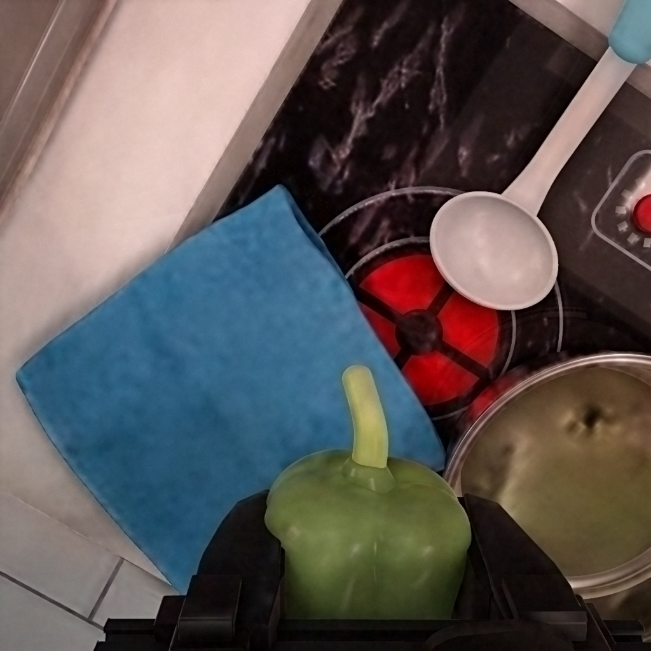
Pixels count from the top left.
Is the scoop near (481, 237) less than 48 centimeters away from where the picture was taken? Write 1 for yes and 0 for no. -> 1
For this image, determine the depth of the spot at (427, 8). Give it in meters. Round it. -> 0.21 meters.
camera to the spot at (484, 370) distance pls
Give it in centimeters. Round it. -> 24 centimeters.
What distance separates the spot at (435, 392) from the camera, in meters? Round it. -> 0.24 meters.
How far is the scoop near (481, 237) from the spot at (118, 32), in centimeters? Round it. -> 13 centimeters.
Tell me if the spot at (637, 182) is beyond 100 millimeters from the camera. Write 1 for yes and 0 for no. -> 1
